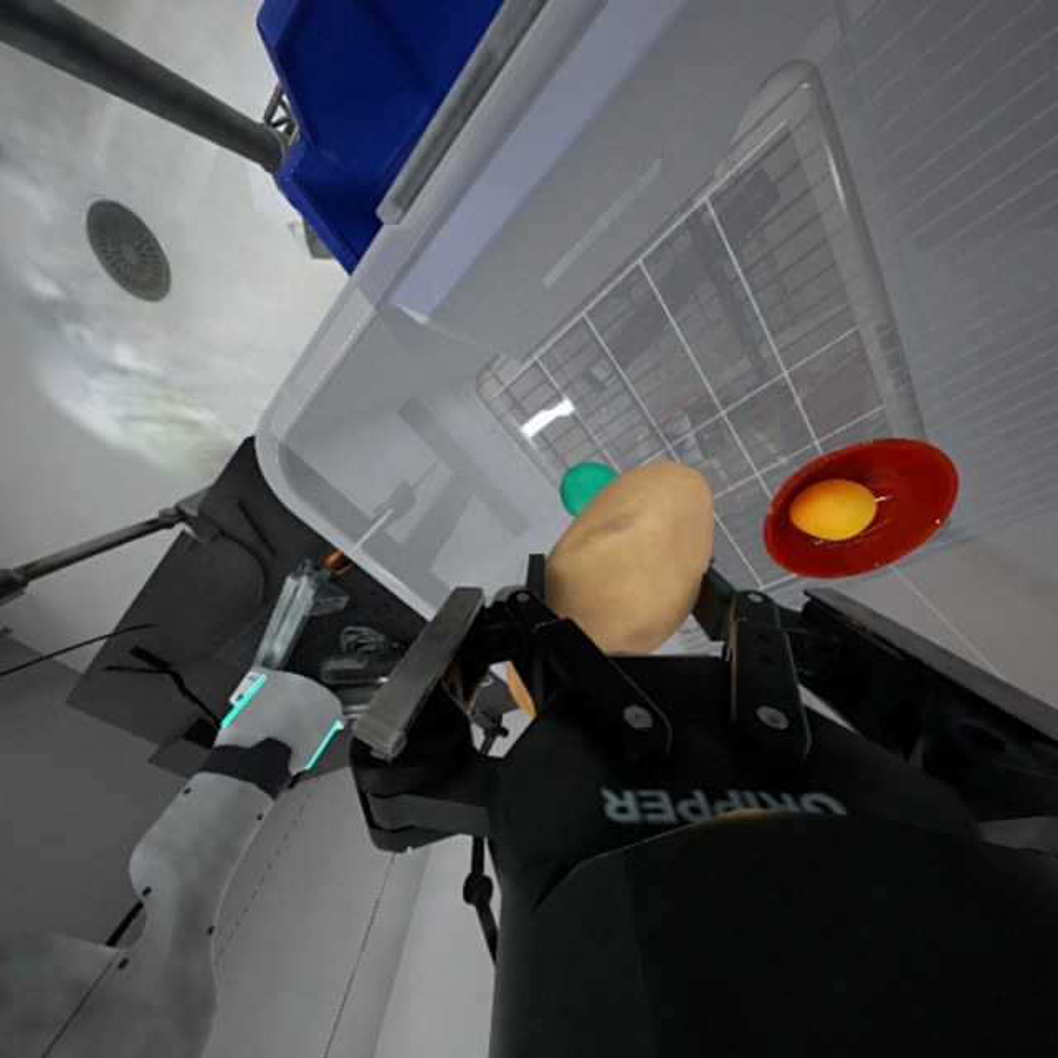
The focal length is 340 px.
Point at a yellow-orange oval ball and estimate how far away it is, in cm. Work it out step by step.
Position in the image: (848, 509)
Edge pixels: (833, 479), (833, 540)
Span in the image = 540 - 479 = 61 px
Physical span ≈ 6.2 cm
Depth = focal length × physical span / span in the image = 340 × 6.2 / 61 = 34.6 cm
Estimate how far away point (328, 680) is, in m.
0.539
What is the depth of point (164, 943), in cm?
34.4
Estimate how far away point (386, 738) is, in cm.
6.3
